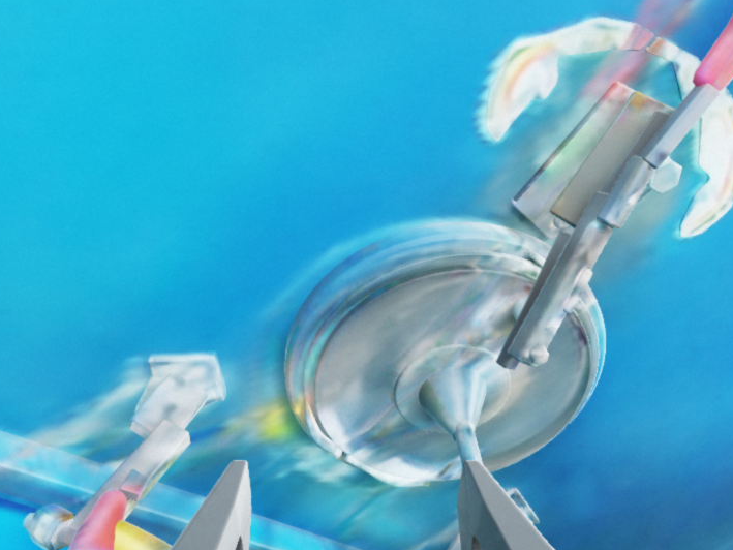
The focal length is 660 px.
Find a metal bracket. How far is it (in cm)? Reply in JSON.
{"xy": [610, 124], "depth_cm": 23.4}
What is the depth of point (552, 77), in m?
0.231
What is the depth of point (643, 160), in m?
0.215
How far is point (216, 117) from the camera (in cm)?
23.6
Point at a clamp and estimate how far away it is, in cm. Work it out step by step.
Position in the image: (181, 392)
Edges: (140, 398), (223, 376)
Span in the image = √((223 - 140)² + (398 - 376)²) = 86 px
Actual span ≈ 4.1 cm
Depth = focal length × actual span / span in the image = 660 × 4.1 / 86 = 31.5 cm
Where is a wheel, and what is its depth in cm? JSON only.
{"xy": [307, 328], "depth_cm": 28.0}
